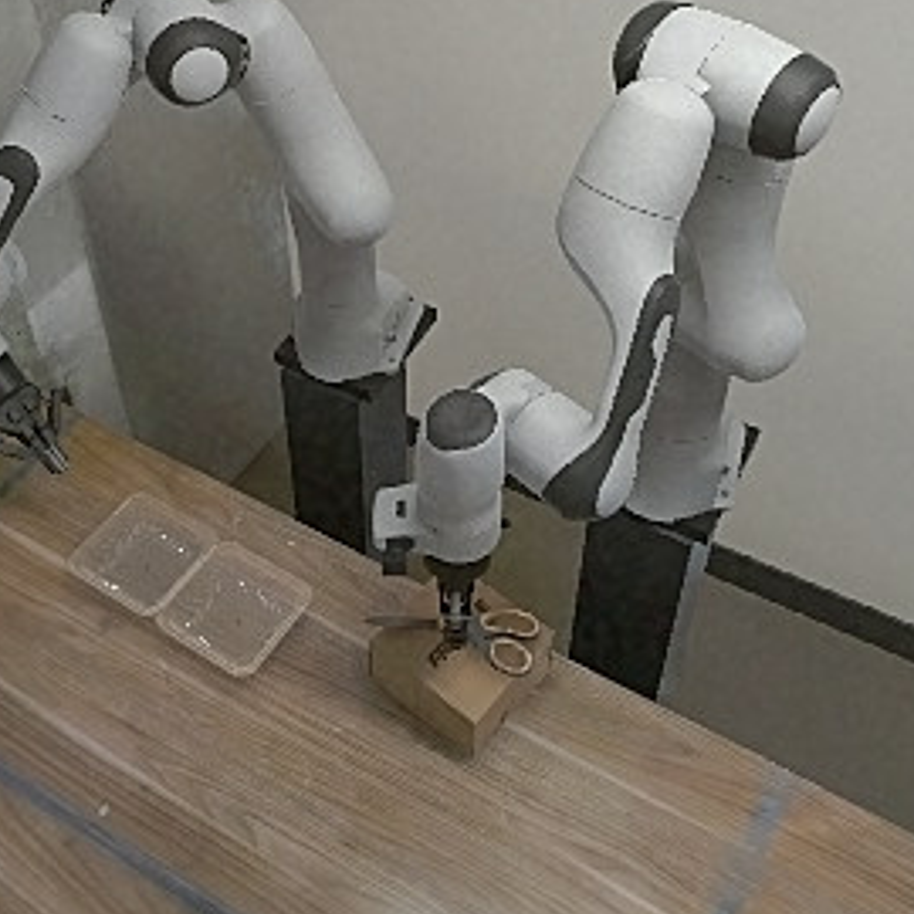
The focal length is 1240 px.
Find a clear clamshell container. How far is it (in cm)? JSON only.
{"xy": [265, 607], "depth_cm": 158.2}
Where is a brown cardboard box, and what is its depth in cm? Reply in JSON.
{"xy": [455, 688], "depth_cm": 138.6}
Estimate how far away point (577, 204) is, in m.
1.165
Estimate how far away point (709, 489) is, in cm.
159.0
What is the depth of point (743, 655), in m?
2.423
